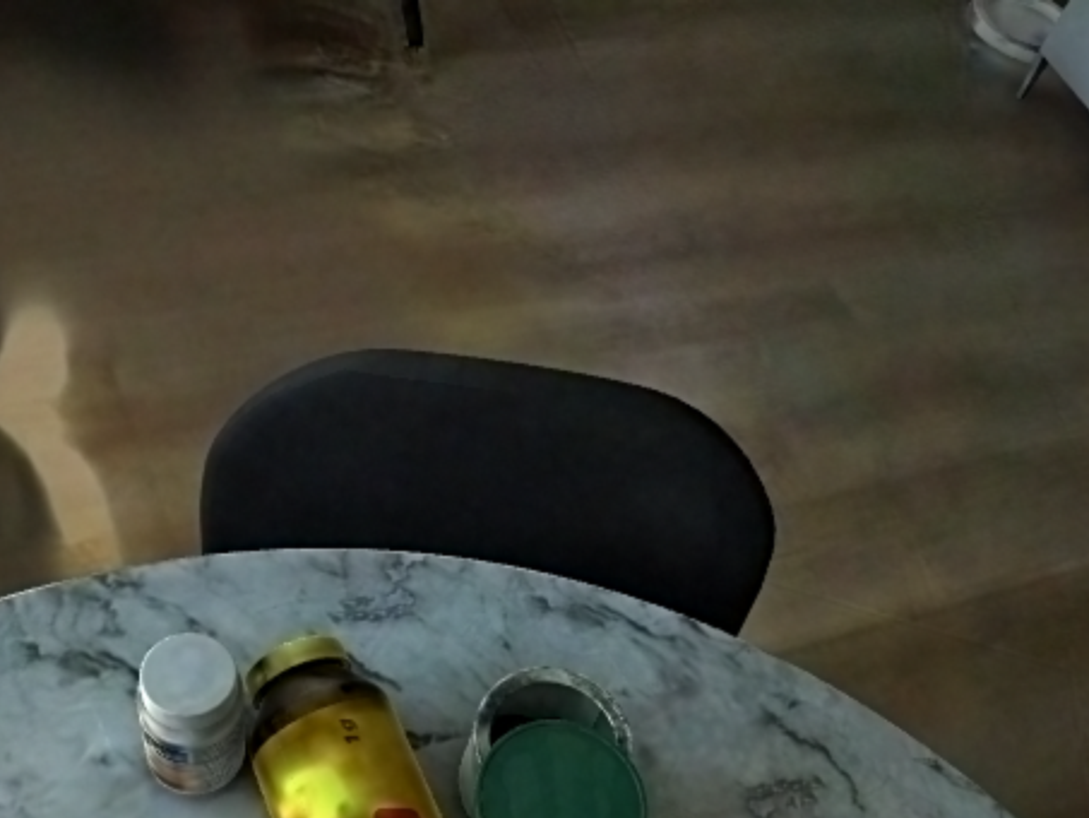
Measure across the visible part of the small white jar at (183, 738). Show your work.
Real size ≈ 4.9 cm
Edge pixels: (144, 743), (245, 731)
Size in pixels = √((245 - 144)² + (743 - 731)²) = 102 px
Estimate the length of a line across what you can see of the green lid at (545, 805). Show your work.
Real size ≈ 8.9 cm
Edge pixels: (474, 805), (646, 805)
Size in pixels = 646 - 474 = 172 px
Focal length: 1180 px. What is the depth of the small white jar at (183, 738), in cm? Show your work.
Depth = focal length × real size / size in pixels = 1180 × 4.9 / 102 = 56.7 cm
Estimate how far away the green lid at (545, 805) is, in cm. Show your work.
Depth = focal length × real size / size in pixels = 1180 × 8.9 / 172 = 61.1 cm
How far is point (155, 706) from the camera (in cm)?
55.8
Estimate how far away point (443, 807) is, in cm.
65.5
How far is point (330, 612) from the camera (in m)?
0.71
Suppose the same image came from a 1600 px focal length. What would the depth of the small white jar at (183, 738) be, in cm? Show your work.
Depth = focal length × real size / size in pixels = 1600 × 4.9 / 102 = 76.9 cm
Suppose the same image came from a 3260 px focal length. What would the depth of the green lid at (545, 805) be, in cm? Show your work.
Depth = focal length × real size / size in pixels = 3260 × 8.9 / 172 = 168.7 cm
